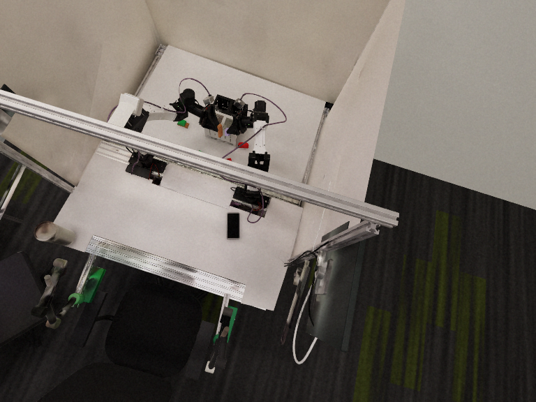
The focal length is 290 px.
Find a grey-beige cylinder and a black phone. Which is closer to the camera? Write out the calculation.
Grey-beige cylinder: at (46, 227), depth ≈ 128.7 cm
Black phone: at (232, 227), depth ≈ 156.6 cm
Compare the depths: 128.7 < 156.6
Answer: grey-beige cylinder
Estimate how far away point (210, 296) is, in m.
2.169
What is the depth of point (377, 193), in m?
2.600
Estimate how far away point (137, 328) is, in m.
1.628
